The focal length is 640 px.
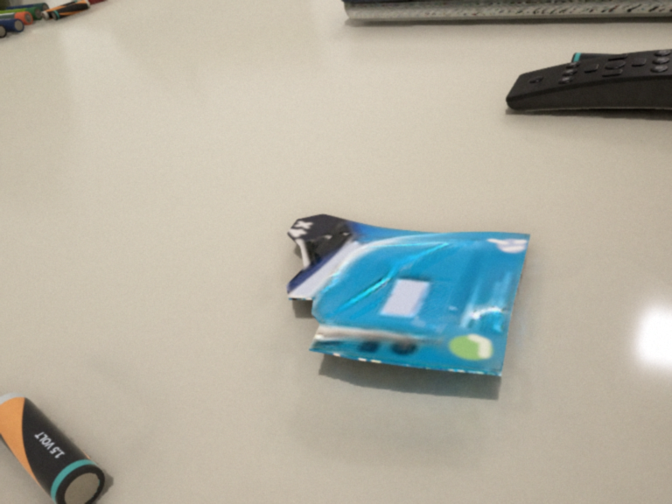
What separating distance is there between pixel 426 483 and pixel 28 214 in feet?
0.85

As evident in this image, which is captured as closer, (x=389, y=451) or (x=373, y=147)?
(x=389, y=451)

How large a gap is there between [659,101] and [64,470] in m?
0.29

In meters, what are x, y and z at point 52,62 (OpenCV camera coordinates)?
(-0.252, -0.168, 0.570)

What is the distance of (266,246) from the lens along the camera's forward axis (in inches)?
10.96

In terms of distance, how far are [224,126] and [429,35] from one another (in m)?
0.18

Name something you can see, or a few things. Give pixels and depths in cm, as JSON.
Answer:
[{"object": "black remote control", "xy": [593, 69], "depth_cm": 32.5}, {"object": "blue packet", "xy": [381, 283], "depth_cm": 22.1}]

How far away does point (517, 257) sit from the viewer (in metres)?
0.23

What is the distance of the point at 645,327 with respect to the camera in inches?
8.13

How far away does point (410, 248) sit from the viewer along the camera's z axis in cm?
24.1

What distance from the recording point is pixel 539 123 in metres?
0.33

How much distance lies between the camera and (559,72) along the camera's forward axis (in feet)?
1.12

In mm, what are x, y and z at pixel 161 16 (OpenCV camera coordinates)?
(-176, -238, 649)

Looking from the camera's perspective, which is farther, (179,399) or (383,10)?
(383,10)

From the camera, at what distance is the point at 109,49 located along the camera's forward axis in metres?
0.58

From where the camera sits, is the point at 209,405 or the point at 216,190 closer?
the point at 209,405

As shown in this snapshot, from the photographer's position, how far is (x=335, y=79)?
43.0 cm

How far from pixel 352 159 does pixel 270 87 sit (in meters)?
0.13
